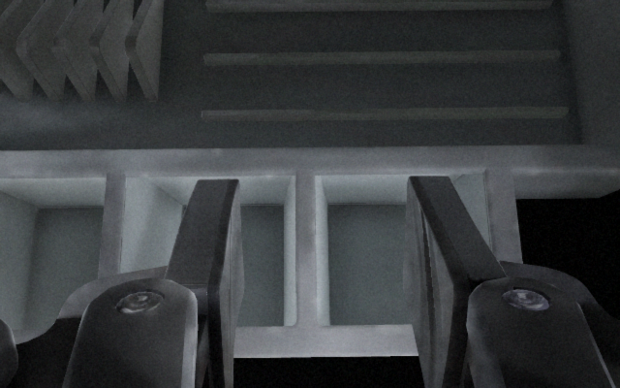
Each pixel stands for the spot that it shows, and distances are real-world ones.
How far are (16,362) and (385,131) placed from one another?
162mm

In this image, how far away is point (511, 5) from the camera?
0.234 m

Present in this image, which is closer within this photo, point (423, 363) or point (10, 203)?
point (423, 363)

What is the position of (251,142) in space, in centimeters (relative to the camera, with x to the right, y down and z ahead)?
(-1.8, -1.6, 22.1)

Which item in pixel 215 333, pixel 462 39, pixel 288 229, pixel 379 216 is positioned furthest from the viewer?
pixel 462 39

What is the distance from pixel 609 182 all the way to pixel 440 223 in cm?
11.2

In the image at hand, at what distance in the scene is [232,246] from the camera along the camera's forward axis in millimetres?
111

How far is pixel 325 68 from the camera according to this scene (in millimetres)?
229

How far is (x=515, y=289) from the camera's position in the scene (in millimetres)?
79

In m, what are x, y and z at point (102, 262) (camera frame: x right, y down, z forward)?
(-0.044, 0.014, 0.155)

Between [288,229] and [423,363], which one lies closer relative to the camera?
[423,363]

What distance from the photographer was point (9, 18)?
0.686 feet

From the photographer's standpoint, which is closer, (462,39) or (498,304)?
(498,304)

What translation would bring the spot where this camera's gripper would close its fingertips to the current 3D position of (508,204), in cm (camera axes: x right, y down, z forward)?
(4.0, -0.4, 3.6)

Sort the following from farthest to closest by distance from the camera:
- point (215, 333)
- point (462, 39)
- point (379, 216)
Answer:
point (462, 39)
point (379, 216)
point (215, 333)

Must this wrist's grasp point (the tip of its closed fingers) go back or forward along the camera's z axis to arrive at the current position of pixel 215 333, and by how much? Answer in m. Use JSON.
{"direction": "back", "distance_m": 0.037}

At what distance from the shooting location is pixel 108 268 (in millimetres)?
154

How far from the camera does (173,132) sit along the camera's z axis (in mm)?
222

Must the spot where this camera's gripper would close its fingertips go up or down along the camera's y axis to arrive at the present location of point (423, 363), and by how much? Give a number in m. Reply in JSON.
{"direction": "down", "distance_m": 0.017}

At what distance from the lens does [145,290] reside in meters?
0.079

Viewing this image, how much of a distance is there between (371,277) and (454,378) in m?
0.117

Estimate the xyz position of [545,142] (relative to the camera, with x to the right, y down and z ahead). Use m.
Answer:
(0.071, -0.016, 0.221)

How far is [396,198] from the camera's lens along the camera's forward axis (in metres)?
0.206

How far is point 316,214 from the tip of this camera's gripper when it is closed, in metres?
0.039

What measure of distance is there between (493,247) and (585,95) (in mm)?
87

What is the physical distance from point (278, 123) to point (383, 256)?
0.170 ft

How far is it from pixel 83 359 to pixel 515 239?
4.35 inches
